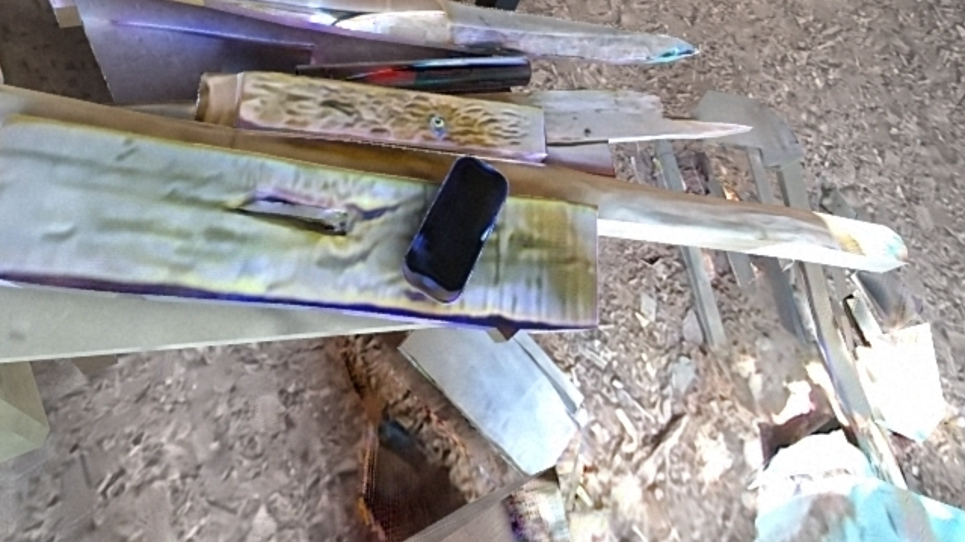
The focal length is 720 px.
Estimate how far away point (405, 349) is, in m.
1.309
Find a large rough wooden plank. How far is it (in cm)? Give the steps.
Location: (246, 207)
Edge pixels: (270, 307), (288, 158)
Size in pixels = √((288 - 270)² + (307 - 158)²) = 150 px
Real size ≈ 11.7 cm
Depth = focal length × real size / size in pixels = 720 × 11.7 / 150 = 56.2 cm
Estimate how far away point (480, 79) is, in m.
0.755
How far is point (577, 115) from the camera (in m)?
0.748
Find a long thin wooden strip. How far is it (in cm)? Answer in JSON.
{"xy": [456, 23], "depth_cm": 78.2}
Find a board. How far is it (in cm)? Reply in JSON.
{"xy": [2, 320], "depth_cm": 49.6}
